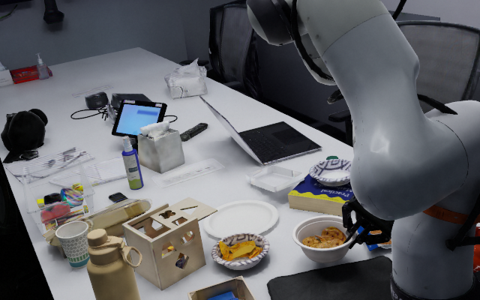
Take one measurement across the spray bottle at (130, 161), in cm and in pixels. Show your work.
Real size ≈ 19.5 cm
Edge pixels: (125, 135), (137, 189)
Size in the image = √((137 − 125)² + (189 − 135)²) = 55 px
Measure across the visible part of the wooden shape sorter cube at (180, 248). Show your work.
Real size ≈ 19.7 cm
Edge pixels: (158, 206), (192, 272)
Size in the image = √((192 − 158)² + (272 − 206)²) = 74 px
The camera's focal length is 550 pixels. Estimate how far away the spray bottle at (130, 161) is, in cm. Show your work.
Depth = focal length × real size ÷ size in the image = 550 × 19.5 ÷ 55 = 195.0 cm
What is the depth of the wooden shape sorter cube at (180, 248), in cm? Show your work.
Depth = focal length × real size ÷ size in the image = 550 × 19.7 ÷ 74 = 146.4 cm
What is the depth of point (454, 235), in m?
0.737
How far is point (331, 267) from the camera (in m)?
1.338
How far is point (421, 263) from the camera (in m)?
0.748
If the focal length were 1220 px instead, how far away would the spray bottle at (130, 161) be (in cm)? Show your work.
Depth = focal length × real size ÷ size in the image = 1220 × 19.5 ÷ 55 = 432.5 cm
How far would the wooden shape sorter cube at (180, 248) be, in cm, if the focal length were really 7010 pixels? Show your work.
Depth = focal length × real size ÷ size in the image = 7010 × 19.7 ÷ 74 = 1866.2 cm
